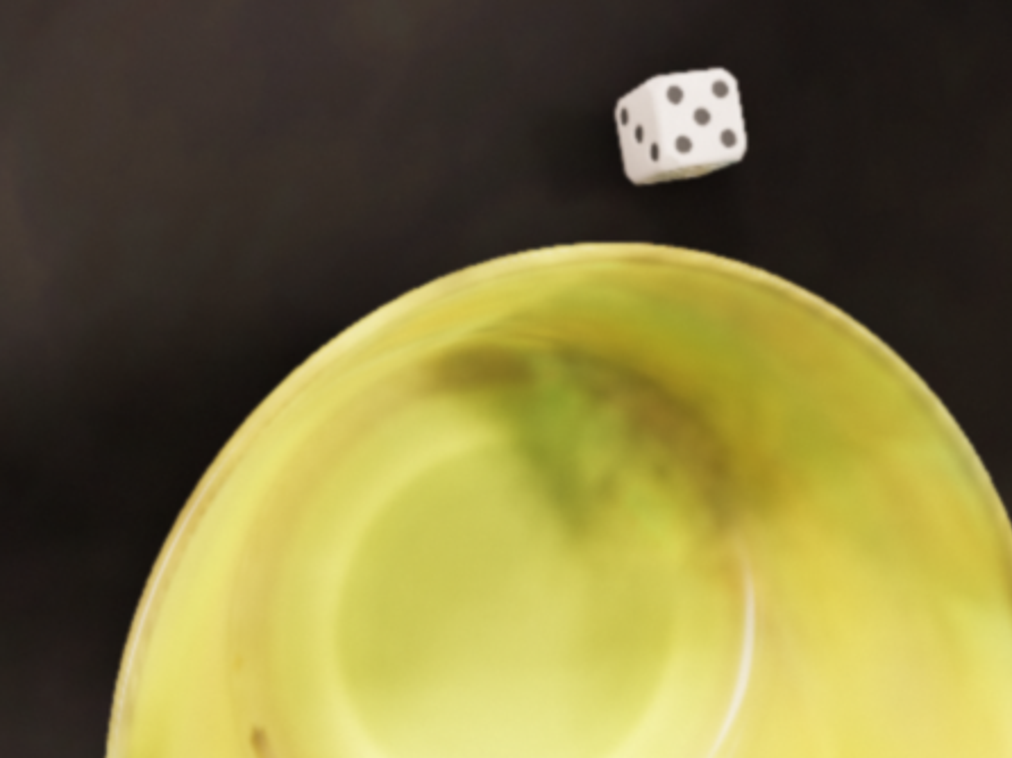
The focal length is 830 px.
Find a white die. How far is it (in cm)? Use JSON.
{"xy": [670, 125], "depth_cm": 13.8}
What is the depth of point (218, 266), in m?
0.138
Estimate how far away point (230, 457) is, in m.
0.091
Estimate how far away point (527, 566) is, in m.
0.145
